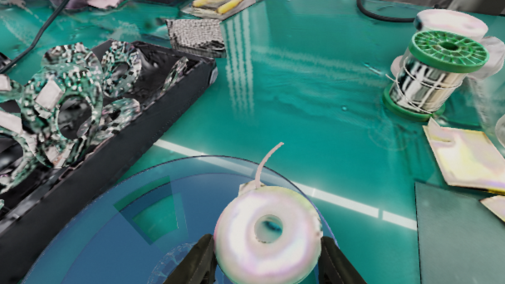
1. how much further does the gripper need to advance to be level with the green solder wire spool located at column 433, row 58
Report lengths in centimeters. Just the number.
14.3
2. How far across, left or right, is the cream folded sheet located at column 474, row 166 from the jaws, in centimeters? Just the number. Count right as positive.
+18.6
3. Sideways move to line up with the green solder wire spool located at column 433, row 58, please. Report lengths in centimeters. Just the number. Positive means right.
+14.4
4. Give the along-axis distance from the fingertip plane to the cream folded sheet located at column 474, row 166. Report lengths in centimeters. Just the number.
9.7
